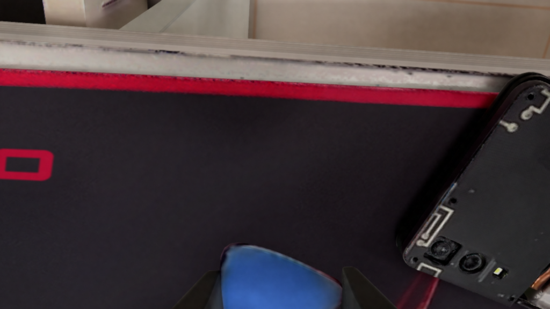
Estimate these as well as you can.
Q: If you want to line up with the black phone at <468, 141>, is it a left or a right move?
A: right
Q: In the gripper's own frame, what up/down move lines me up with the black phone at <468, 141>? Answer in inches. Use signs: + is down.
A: -0.7
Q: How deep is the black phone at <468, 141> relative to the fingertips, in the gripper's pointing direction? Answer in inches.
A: 1.9
